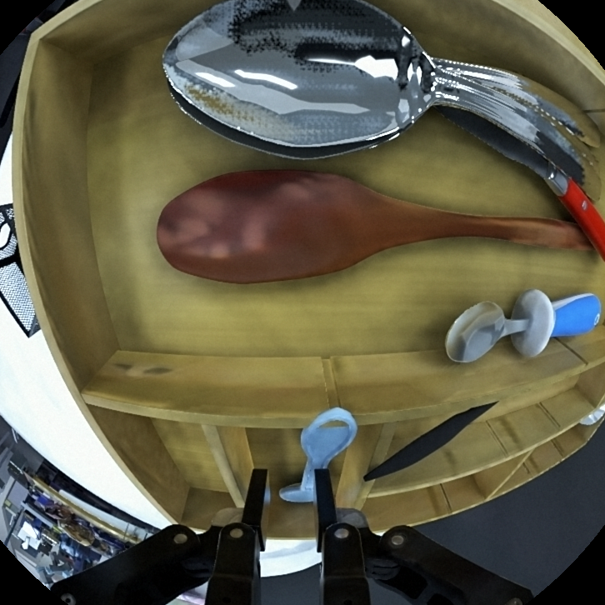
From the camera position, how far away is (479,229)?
8.1cm

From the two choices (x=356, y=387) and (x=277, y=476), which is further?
(x=277, y=476)

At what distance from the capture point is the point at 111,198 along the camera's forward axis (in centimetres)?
8.2

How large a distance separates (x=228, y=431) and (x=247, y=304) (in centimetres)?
5.3

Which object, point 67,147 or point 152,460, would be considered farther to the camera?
point 152,460

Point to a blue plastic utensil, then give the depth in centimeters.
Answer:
(321, 444), 9.3 centimeters

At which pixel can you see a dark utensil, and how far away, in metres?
(386, 467), 0.092 metres

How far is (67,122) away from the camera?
56 millimetres

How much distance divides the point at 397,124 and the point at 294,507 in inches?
9.23

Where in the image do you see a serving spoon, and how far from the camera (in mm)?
[290,72], 59 mm

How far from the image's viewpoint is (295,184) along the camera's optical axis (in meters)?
0.077

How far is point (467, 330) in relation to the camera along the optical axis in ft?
0.305

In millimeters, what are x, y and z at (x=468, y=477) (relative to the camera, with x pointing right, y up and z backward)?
(149, -156, -167)

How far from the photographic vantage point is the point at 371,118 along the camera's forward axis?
0.062 meters

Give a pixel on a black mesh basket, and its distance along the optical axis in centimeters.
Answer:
[17, 258], 19.3 centimeters

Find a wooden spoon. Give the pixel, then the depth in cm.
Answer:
(252, 227), 8.6 cm

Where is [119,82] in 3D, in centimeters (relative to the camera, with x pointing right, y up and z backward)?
(-7.4, 9.0, -6.1)

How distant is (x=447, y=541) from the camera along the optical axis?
302mm

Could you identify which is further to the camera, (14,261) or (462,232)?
(14,261)

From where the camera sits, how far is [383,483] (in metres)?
0.111

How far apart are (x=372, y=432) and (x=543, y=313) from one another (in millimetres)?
92

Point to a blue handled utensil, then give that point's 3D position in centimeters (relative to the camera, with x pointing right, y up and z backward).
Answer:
[473,327], at (7.1, -1.0, -9.3)

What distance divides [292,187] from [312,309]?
0.155 ft
